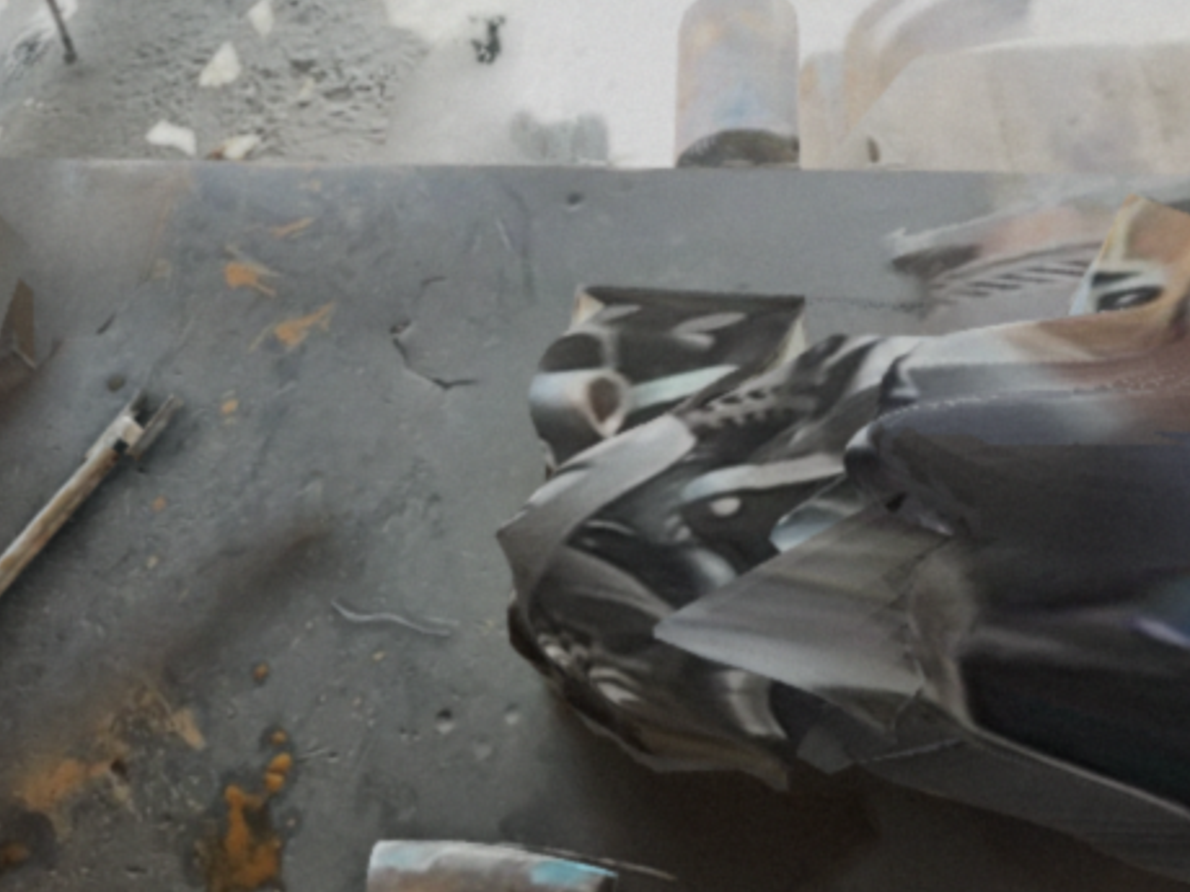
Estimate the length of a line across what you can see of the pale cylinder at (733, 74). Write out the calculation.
Real span ~ 13.4 cm
Opposite edges: (675, 74), (799, 74)
Span in the image = 799 - 675 = 124 px
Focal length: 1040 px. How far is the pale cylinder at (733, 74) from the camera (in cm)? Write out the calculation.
Distance from the camera = focal length * real span / span in the image = 1040 * 13.4 / 124 = 112.4 cm
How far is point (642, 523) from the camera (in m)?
0.445
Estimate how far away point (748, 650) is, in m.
0.366
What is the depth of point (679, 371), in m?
0.557
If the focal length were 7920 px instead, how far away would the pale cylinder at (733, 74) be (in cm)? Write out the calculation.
Distance from the camera = focal length * real span / span in the image = 7920 * 13.4 / 124 = 855.9 cm
